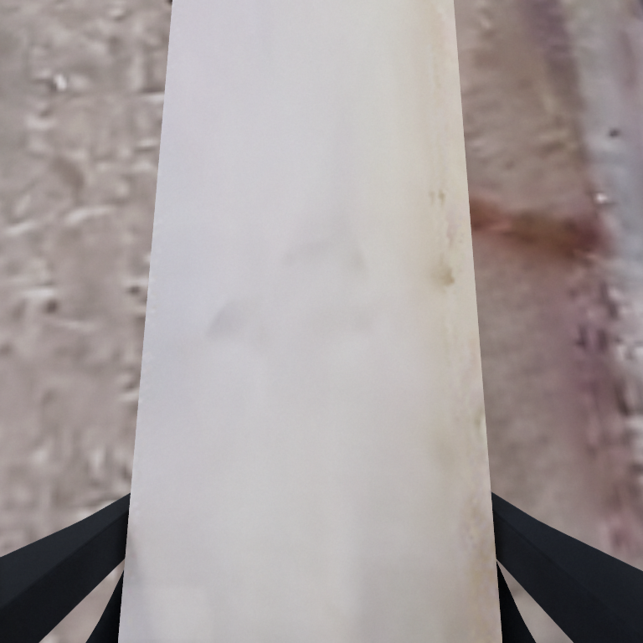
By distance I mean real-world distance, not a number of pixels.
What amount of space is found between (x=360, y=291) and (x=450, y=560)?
5.9 centimetres

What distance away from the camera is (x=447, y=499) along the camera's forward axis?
91 millimetres

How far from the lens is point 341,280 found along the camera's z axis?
10.0 centimetres

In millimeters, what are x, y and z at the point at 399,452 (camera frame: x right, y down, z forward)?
(17, 28, 92)

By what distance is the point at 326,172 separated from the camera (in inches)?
4.17

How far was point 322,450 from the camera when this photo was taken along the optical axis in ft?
0.304

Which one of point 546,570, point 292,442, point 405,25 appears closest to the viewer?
point 546,570

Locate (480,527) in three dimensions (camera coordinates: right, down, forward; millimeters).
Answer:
(33, 43, 89)

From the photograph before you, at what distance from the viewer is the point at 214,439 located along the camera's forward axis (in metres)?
0.093

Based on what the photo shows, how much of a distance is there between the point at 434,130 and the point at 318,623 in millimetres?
114

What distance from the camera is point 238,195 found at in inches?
4.12

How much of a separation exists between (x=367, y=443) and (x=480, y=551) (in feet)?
0.102

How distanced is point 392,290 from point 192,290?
0.046 m

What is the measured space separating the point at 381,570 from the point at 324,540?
0.013 m

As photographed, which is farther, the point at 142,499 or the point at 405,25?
the point at 405,25

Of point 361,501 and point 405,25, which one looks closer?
point 361,501

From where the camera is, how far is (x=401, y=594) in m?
0.087

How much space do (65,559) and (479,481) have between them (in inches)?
3.07

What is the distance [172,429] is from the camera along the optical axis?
0.093 meters

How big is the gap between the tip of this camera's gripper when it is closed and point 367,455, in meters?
0.037

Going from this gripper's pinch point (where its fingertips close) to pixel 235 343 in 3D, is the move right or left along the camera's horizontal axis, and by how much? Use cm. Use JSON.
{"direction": "left", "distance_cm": 1.7}

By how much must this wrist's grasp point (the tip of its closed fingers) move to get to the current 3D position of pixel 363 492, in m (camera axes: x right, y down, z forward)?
(0.011, -0.012, -0.031)

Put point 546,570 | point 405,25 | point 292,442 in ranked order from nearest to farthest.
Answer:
point 546,570 < point 292,442 < point 405,25

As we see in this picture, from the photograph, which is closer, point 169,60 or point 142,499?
point 142,499

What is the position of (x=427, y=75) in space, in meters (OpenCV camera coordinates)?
(0.027, -0.063, 0.112)

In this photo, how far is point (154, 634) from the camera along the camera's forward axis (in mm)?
85
